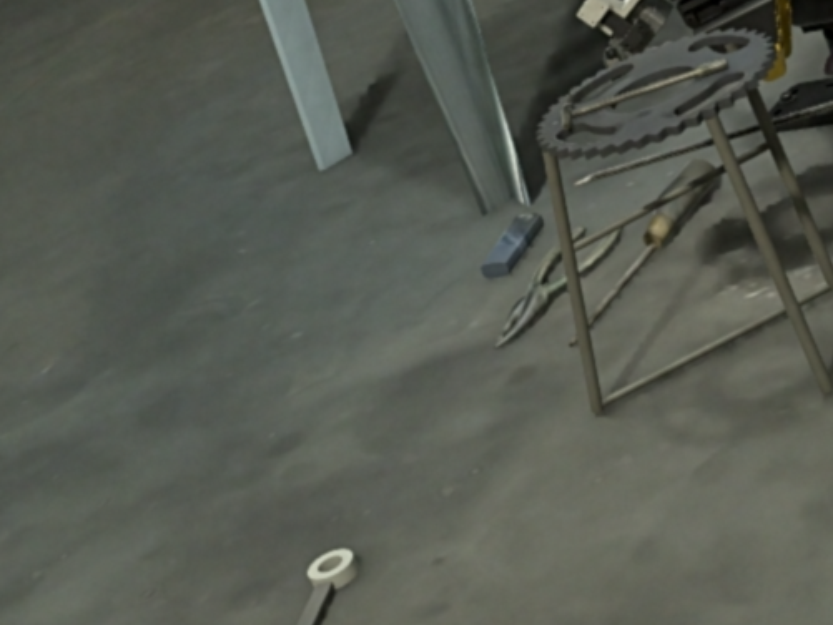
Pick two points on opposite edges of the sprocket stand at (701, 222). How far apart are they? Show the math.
True span: about 17.2 cm
Endpoints: (561, 250), (806, 202)
Span in pixels = sqrt((806 - 561)^2 + (250 - 202)^2) = 250 px
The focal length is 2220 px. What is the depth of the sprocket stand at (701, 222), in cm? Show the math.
Distance = focal length * true span / span in pixels = 2220 * 17.2 / 250 = 152.7 cm
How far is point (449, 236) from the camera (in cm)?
189.5
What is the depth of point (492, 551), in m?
1.389
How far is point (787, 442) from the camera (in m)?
1.353
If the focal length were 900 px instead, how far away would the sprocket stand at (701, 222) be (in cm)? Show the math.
Distance = focal length * true span / span in pixels = 900 * 17.2 / 250 = 61.9 cm
